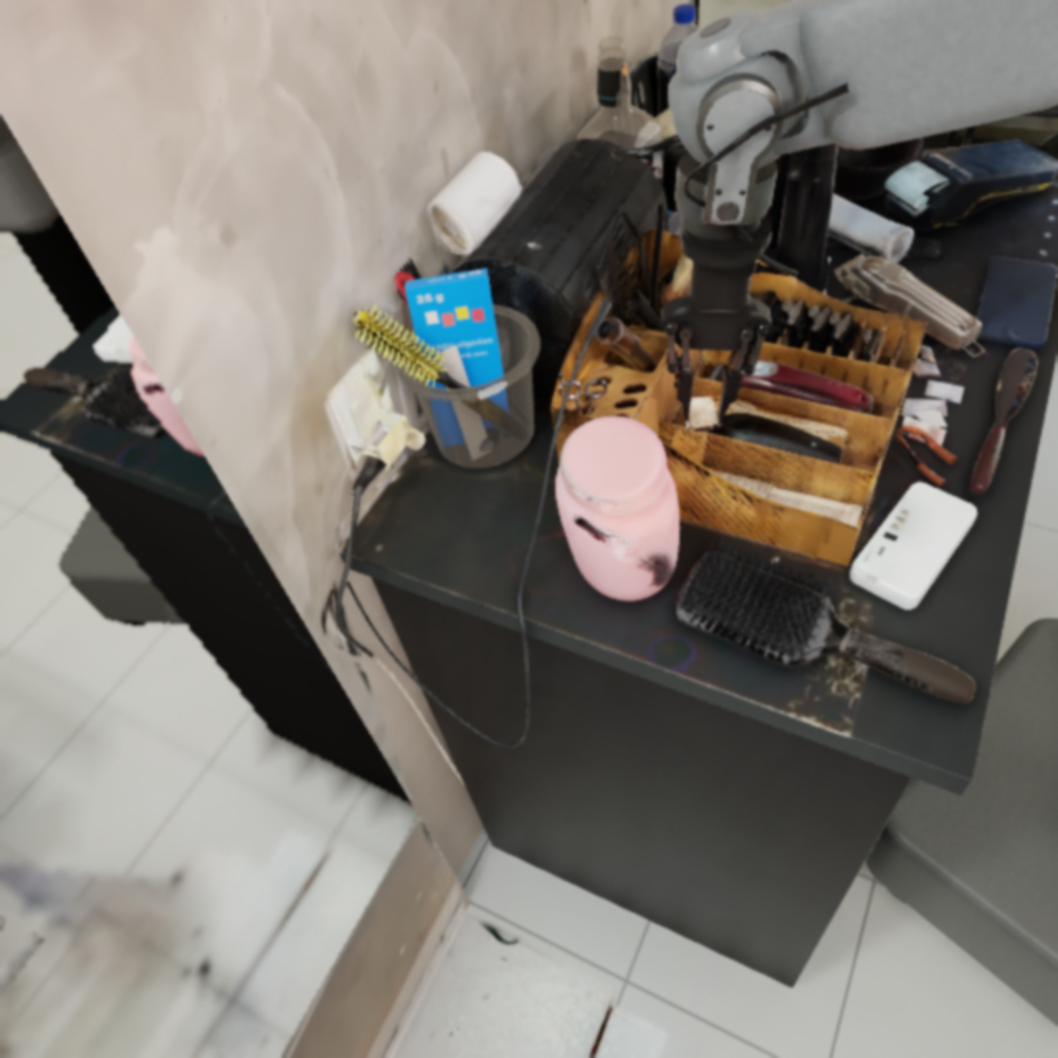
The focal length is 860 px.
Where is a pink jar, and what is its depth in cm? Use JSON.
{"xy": [622, 552], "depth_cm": 75.5}
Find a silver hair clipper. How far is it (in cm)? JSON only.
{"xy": [881, 283], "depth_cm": 102.8}
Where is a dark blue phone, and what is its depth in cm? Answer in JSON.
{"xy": [1015, 283], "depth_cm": 105.0}
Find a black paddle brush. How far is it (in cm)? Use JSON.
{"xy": [746, 600], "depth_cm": 79.7}
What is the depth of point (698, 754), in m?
0.946
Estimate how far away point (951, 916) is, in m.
1.393
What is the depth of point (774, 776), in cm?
90.0
